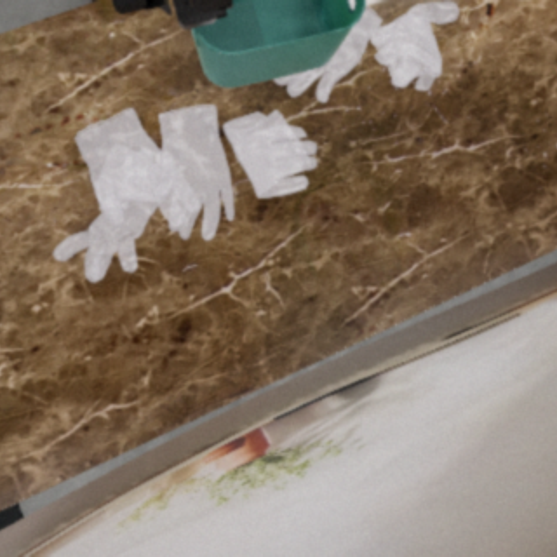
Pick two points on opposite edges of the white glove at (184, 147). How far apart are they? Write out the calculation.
Physical size ≈ 17.9 cm
Opposite edges: (178, 109), (196, 216)
Size in pixels = √((196 - 178)² + (216 - 109)²) = 109 px
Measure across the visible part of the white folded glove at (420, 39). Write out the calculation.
Physical size ≈ 12.6 cm
Opposite edges: (406, 14), (440, 76)
Size in pixels = √((440 - 406)² + (76 - 14)²) = 71 px
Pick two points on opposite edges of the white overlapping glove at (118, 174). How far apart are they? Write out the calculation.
Physical size ≈ 11.5 cm
Opposite edges: (92, 184), (159, 160)
Size in pixels = √((159 - 92)² + (184 - 160)²) = 71 px
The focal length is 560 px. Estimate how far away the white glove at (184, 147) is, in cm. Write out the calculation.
Distance = focal length × physical size / size in pixels = 560 × 17.9 / 109 = 92.0 cm
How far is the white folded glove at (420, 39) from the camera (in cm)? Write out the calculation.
Distance = focal length × physical size / size in pixels = 560 × 12.6 / 71 = 99.4 cm
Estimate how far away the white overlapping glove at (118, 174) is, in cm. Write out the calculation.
Distance = focal length × physical size / size in pixels = 560 × 11.5 / 71 = 90.7 cm
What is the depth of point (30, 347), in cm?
88.5
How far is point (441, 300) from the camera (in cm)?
98.6
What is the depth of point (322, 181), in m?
0.970
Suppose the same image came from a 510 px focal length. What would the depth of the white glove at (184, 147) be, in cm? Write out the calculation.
Distance = focal length × physical size / size in pixels = 510 × 17.9 / 109 = 83.8 cm
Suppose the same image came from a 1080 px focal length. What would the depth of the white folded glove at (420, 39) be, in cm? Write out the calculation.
Distance = focal length × physical size / size in pixels = 1080 × 12.6 / 71 = 191.7 cm
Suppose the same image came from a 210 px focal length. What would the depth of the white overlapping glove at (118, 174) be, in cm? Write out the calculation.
Distance = focal length × physical size / size in pixels = 210 × 11.5 / 71 = 34.0 cm
